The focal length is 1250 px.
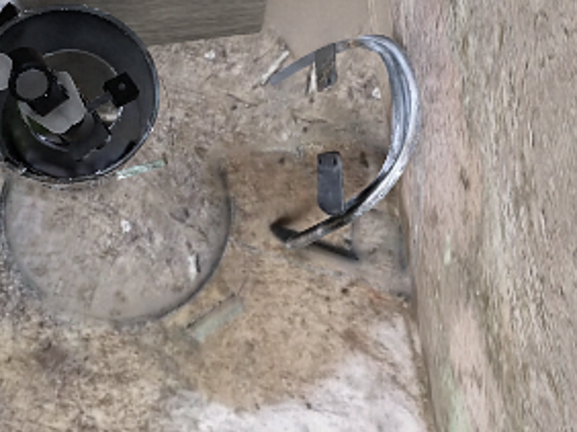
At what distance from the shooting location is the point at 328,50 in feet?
6.67

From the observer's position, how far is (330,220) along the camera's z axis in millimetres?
2019

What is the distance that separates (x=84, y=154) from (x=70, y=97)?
109mm

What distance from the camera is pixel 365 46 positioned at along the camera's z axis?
1986 millimetres

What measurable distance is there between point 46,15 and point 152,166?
308 mm

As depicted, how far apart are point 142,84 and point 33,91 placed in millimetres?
297

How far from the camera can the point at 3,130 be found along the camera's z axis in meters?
2.04

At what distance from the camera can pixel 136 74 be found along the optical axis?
2023 millimetres

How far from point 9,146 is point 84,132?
0.723 ft

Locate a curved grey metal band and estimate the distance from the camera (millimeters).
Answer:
(328, 195), 2022 millimeters

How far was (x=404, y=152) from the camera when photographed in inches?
75.06

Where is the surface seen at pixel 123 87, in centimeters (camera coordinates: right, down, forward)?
(-25.0, -19.6, 189.3)

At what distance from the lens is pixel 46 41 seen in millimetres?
2024

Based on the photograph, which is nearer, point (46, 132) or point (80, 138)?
point (80, 138)

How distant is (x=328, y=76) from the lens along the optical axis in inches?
80.00

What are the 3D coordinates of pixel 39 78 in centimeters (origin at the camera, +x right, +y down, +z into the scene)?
(-34.8, -19.2, 173.8)

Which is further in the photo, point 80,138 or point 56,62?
point 56,62
